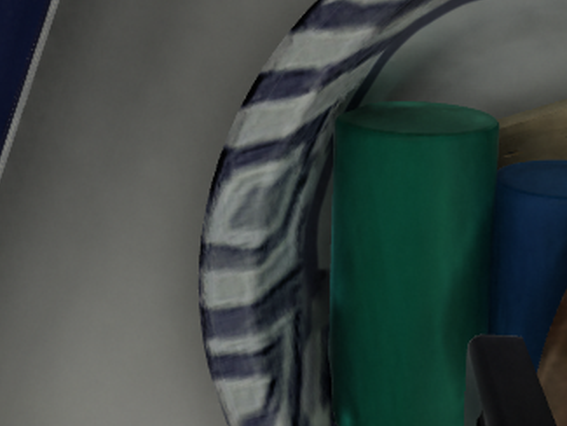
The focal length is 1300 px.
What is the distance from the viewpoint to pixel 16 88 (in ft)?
0.699

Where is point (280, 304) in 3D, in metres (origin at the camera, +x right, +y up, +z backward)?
(-0.001, -0.017, -0.242)

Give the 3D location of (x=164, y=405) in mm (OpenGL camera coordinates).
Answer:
(-25, -41, -277)

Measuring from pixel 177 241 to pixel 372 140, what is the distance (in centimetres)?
5.7

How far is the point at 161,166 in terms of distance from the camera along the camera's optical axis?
0.262m

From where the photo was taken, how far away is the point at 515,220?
239mm

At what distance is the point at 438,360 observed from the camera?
9.36 inches

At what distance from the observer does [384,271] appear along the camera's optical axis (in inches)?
9.21

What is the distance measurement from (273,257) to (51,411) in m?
0.069

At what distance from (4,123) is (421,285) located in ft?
0.256

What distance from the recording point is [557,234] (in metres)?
0.235

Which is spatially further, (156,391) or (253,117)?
(156,391)

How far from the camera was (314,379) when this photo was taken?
25.3 cm

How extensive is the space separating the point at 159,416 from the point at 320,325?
0.044 metres

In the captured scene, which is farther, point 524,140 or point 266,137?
point 524,140

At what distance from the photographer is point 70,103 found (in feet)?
0.844

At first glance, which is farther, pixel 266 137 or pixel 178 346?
pixel 178 346
